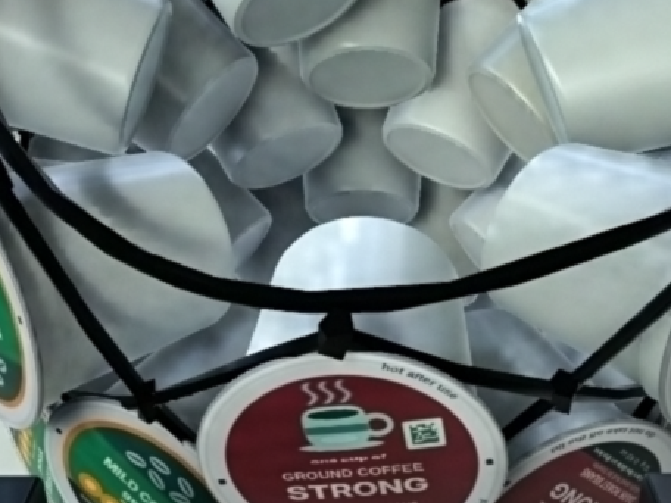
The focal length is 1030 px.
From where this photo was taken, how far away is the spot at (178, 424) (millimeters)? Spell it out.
One hundred seventy-five millimetres.
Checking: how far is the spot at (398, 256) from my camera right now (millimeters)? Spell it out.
One hundred seventy-seven millimetres.
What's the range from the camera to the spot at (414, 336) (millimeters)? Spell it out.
One hundred sixty millimetres.
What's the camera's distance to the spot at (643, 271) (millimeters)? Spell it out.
One hundred seventy-two millimetres.
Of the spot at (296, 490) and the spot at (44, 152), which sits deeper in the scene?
The spot at (44, 152).
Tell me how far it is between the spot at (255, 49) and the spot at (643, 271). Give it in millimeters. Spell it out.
One hundred fifty-three millimetres.
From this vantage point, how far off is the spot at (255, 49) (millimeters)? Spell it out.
Two hundred ninety-one millimetres.
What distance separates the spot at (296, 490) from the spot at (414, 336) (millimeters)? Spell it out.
Thirty-three millimetres.
